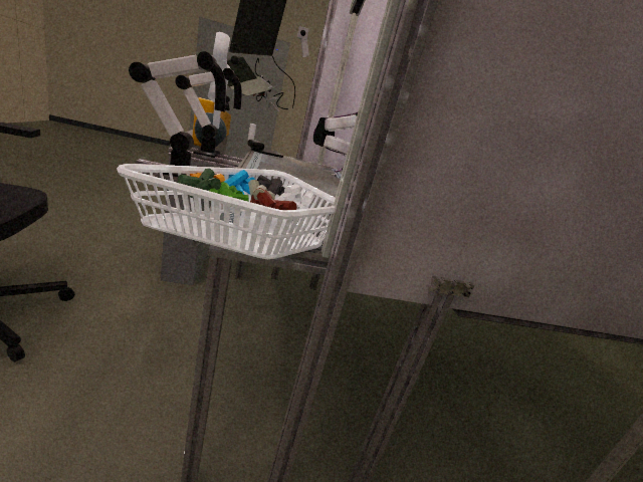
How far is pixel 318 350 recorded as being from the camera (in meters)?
0.647

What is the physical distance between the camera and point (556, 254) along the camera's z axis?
0.678m

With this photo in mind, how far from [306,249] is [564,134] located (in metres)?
0.499

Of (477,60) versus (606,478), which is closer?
(477,60)

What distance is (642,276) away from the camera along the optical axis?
0.725m

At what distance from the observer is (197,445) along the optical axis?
0.793 metres

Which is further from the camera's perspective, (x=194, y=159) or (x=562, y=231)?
(x=194, y=159)

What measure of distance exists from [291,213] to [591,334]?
0.768 m

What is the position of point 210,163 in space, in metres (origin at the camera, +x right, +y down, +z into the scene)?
(-0.431, -0.301, 1.245)

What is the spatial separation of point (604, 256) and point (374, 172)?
55.4cm

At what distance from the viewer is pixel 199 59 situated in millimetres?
805

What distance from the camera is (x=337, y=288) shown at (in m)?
0.596

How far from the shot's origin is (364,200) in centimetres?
53.6

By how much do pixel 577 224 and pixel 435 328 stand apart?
1.136 feet

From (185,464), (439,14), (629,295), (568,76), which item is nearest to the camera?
(439,14)

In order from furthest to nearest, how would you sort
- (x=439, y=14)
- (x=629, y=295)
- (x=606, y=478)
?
(x=606, y=478)
(x=629, y=295)
(x=439, y=14)

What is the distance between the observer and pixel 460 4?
19.16 inches

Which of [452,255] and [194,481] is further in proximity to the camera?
[194,481]

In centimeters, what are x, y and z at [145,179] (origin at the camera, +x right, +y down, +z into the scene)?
(-27.4, -9.6, 49.6)

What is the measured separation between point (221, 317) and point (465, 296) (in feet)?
1.657

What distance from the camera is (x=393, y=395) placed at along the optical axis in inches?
30.59

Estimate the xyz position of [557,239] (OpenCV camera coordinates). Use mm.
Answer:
(472, -3, 664)

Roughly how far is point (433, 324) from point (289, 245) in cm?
37.8
